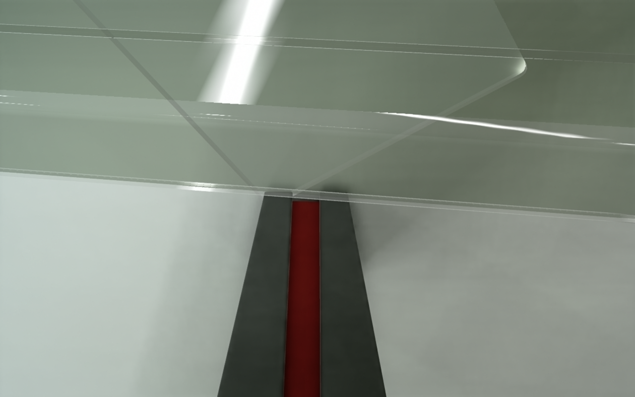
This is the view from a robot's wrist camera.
From the viewpoint of this photo, point (433, 341) is 5.6 inches away.
The distance separating point (433, 341) and point (419, 385) is roughly 0.6 inches.
Seen from the camera, point (51, 388) lies at a depth of 6.0 inches.
From where the picture was taken, point (277, 391) is about 3.3 inches away.
